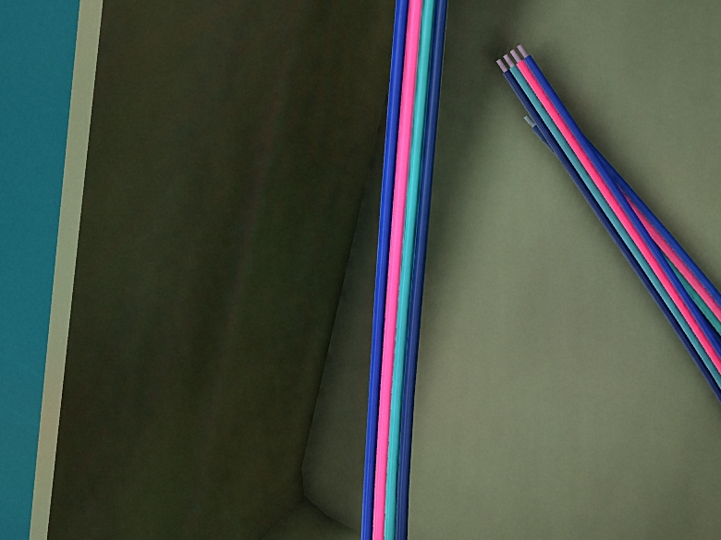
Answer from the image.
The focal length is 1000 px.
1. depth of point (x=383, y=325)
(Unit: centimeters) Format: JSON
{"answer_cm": 10.4}
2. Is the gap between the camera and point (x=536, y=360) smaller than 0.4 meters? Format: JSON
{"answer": true}
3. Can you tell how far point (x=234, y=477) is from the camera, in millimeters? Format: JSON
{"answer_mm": 162}
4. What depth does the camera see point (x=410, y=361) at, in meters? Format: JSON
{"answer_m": 0.103}
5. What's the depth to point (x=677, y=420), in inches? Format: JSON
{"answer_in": 6.1}
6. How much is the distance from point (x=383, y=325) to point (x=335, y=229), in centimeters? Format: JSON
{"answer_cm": 5.9}
